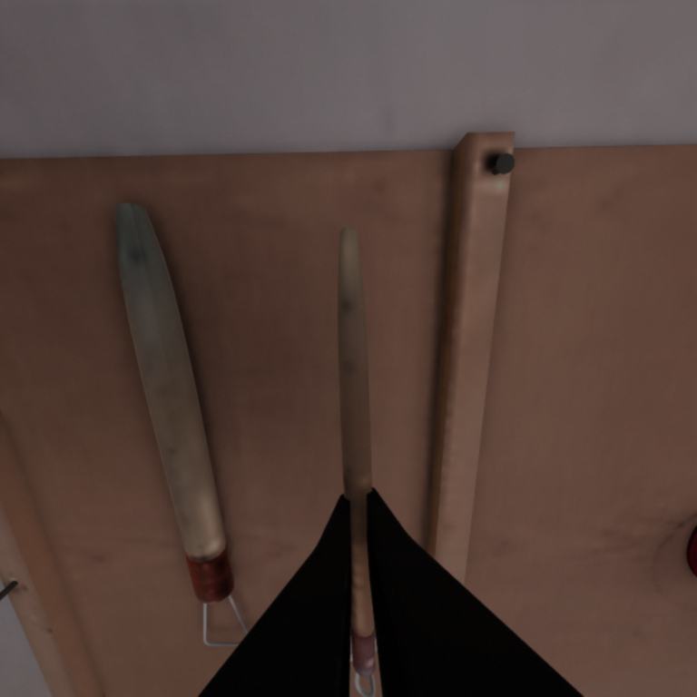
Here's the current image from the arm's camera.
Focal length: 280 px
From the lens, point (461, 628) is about 1.7 inches away.
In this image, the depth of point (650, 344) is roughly 6.1 inches.
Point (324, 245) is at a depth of 5.6 inches.
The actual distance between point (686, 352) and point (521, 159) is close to 5.6 inches.
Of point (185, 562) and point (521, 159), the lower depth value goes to point (521, 159).
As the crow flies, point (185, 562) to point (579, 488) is 10.3 inches.
